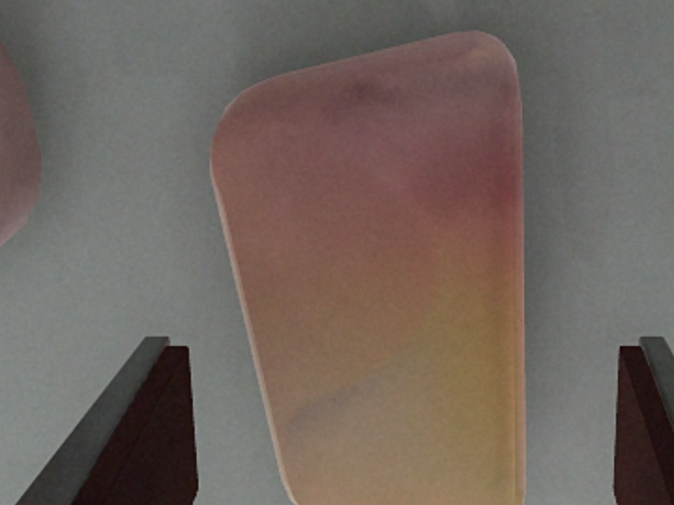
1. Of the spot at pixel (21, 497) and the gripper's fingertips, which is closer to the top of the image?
the gripper's fingertips
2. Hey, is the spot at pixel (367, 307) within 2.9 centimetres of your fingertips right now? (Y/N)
Y
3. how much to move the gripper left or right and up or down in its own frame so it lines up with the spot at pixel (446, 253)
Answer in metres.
0.006 right; 0.023 up
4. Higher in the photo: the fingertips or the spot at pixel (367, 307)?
the spot at pixel (367, 307)
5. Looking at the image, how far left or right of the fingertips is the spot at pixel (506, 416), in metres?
0.015 right
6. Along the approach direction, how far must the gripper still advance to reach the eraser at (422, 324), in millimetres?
7
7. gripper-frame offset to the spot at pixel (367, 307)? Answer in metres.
0.006 left; 0.014 up; 0.006 forward
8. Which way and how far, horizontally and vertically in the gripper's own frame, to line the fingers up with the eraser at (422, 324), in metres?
0.002 right; 0.012 up
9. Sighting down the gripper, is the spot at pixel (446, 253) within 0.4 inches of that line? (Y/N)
N
